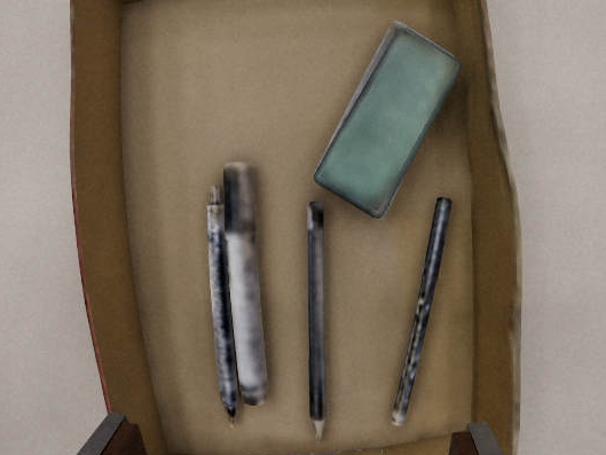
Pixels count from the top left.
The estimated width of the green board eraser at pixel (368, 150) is 4.5 cm.
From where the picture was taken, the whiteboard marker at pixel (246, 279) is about 25.7 cm away.
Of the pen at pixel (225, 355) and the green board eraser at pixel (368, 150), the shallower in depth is the green board eraser.
